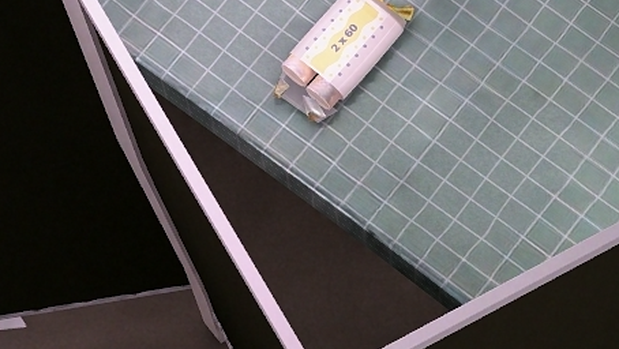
depth reading for the spot at pixel (341, 37): 324 cm
the spot at pixel (100, 21) observed depth: 222 cm
the spot at pixel (36, 203) vs the spot at pixel (604, 239) depth delta: 98 cm
depth of the spot at pixel (25, 146): 285 cm
estimated depth of the spot at pixel (398, 56): 327 cm
